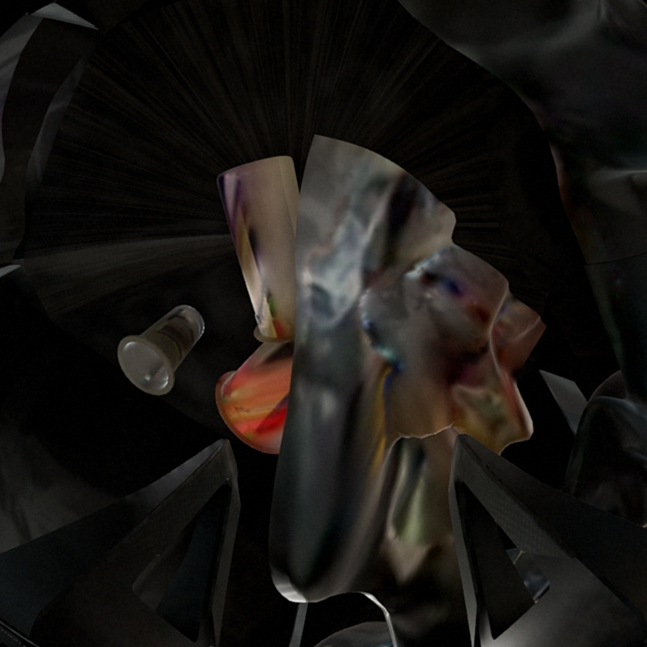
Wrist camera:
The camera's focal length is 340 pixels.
- Find the distance between the cup located at (150, 360) and the camera.
- around 195 millimetres
- is the camera less than 400 millimetres away from point (559, 286)
Reply YES or NO.
- YES
- In terms of distance from the camera, does point (331, 584) exceed point (118, 150)? Reply YES or NO.
- NO
- Which is closer to the camera if you compare point (232, 402) and point (511, 204)?
- point (511, 204)
- Point (307, 448) and point (540, 326): which of them is farther from the lens?
- point (540, 326)
- Distance of point (540, 326) relative to the cup located at (150, 360)?
- around 224 millimetres
